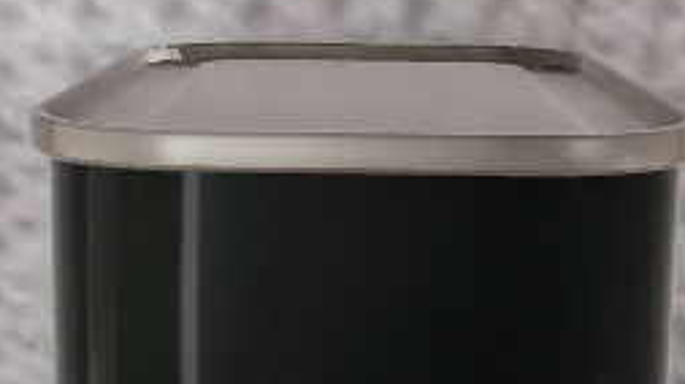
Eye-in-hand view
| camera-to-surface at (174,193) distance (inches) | 4.8 |
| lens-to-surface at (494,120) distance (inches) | 5.5 |
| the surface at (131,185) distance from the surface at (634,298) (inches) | 1.6 |
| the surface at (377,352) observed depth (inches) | 4.8 |
